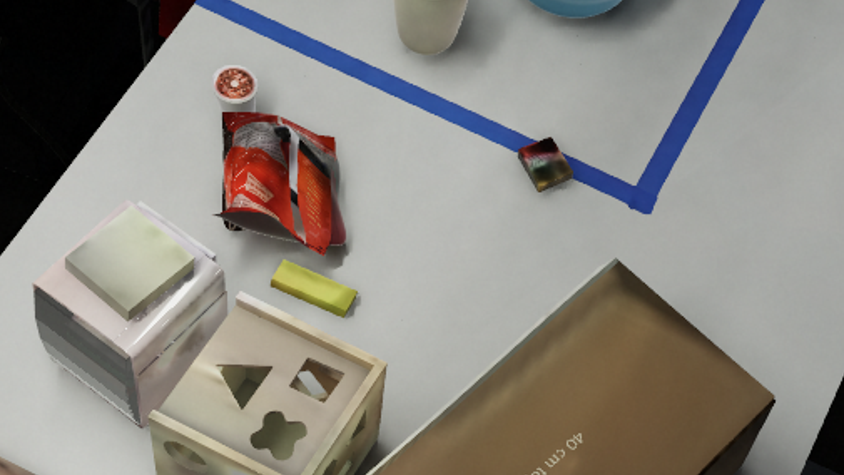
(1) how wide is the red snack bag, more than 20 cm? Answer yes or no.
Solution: No.
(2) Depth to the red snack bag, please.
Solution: 157 cm.
